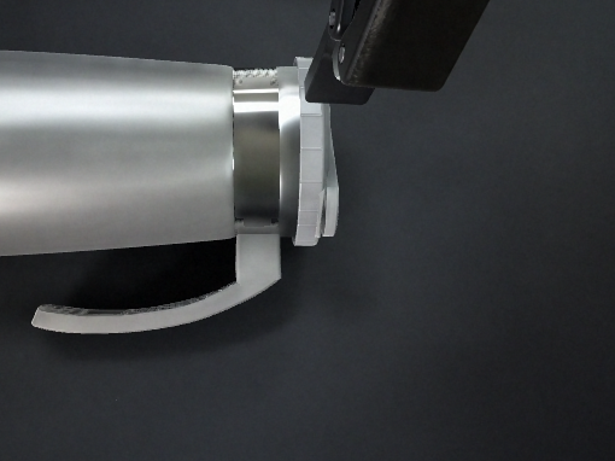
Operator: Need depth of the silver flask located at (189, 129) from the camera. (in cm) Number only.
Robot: 32.8
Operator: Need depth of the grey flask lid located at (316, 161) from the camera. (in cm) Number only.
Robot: 33.0
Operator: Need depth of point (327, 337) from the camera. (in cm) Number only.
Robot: 38.3
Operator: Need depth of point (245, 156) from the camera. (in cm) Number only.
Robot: 33.2
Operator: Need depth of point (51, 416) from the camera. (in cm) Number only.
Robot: 36.2
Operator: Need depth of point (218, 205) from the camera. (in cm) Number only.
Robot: 33.9
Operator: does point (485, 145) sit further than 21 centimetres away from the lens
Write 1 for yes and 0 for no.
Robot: 1
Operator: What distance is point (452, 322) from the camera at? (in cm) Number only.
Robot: 38.9
